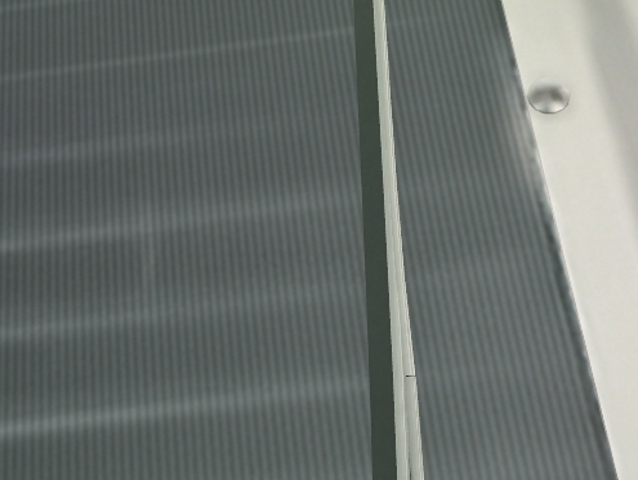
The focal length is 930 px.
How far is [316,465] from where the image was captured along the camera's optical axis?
0.617 feet

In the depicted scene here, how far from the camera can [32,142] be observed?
0.746 ft

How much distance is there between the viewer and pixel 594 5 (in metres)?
0.227

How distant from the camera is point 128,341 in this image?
20.3 centimetres

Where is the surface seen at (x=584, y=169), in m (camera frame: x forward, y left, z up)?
(0.209, -0.060, 0.016)

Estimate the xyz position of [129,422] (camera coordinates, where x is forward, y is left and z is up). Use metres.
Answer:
(0.196, 0.040, -0.038)

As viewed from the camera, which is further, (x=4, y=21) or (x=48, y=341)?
(x=4, y=21)

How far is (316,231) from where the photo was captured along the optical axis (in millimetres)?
210

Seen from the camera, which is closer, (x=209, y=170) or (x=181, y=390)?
(x=181, y=390)

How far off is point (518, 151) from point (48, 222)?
11.0 centimetres

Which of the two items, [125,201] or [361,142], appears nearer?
[361,142]

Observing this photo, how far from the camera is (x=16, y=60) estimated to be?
0.239 meters

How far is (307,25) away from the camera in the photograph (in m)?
0.235

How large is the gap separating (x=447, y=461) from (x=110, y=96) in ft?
0.395

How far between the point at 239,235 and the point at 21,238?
0.168 feet

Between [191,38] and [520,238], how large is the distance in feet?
0.318

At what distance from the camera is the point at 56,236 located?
0.709 feet
